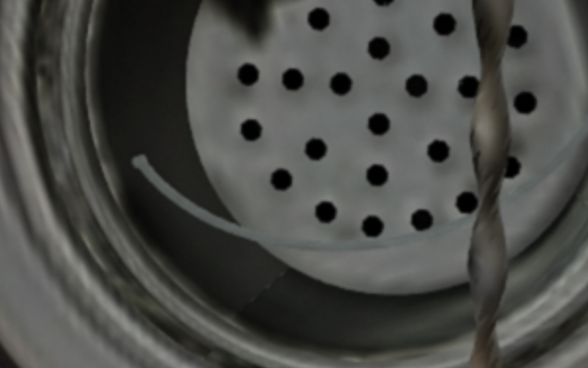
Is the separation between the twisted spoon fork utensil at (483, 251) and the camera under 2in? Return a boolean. false
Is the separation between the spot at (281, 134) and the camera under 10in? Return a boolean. true
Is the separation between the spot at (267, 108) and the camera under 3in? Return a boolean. false
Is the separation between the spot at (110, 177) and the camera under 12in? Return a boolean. true
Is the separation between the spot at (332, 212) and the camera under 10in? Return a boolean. true
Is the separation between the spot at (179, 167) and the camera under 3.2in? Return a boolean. false
